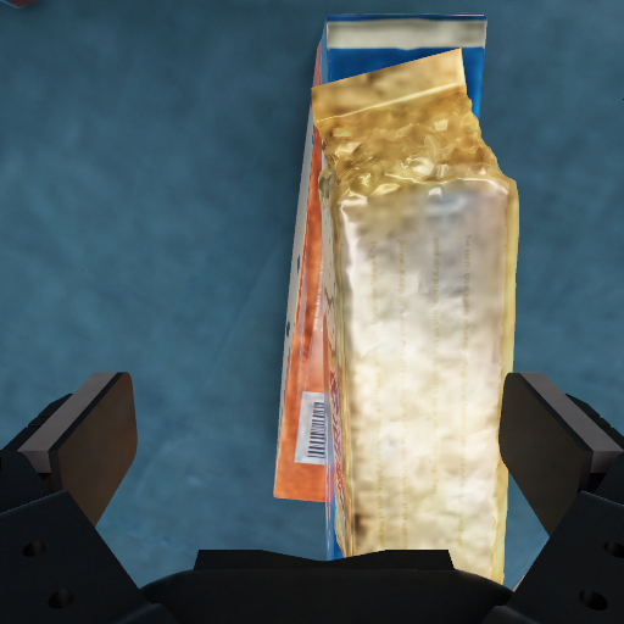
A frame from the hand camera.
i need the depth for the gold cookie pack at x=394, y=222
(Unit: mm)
roughly 156 mm
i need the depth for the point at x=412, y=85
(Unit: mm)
roughly 165 mm
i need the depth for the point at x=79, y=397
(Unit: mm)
roughly 109 mm
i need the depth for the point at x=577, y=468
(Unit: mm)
roughly 92 mm
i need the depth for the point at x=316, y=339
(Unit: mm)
roughly 265 mm
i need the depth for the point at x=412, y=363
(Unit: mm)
roughly 169 mm
